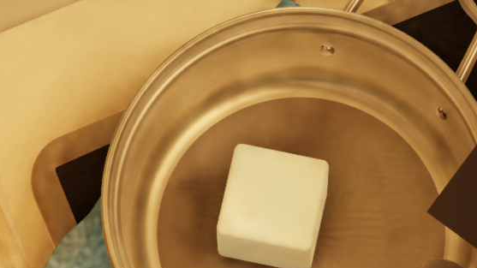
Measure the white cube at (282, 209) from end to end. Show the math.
Physical span ≈ 2.6 cm
Edge pixels: (223, 197), (321, 218)
Span in the image = √((321 − 223)² + (218 − 197)²) = 100 px
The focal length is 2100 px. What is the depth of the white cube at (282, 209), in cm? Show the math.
Depth = focal length × physical span ÷ span in the image = 2100 × 2.6 ÷ 100 = 54.6 cm
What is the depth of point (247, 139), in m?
0.56
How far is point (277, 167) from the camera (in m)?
0.53
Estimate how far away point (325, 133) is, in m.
0.56
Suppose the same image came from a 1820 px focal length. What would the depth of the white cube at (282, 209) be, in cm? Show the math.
Depth = focal length × physical span ÷ span in the image = 1820 × 2.6 ÷ 100 = 47.3 cm
